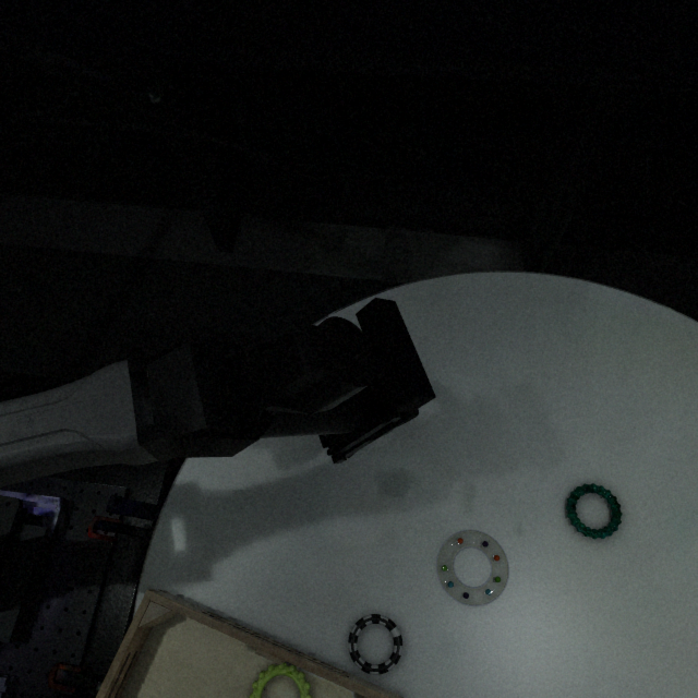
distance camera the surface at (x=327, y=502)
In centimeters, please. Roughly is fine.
74 cm
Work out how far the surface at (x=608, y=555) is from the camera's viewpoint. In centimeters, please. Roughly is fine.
70 cm
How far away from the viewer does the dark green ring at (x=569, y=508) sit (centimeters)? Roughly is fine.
71 cm
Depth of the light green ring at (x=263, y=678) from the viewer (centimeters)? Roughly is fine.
65 cm
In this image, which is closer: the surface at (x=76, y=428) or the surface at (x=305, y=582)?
the surface at (x=76, y=428)
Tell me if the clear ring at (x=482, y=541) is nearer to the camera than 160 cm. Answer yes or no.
yes
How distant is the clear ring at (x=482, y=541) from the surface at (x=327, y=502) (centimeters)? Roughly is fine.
19 cm
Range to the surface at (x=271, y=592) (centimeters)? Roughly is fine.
70 cm
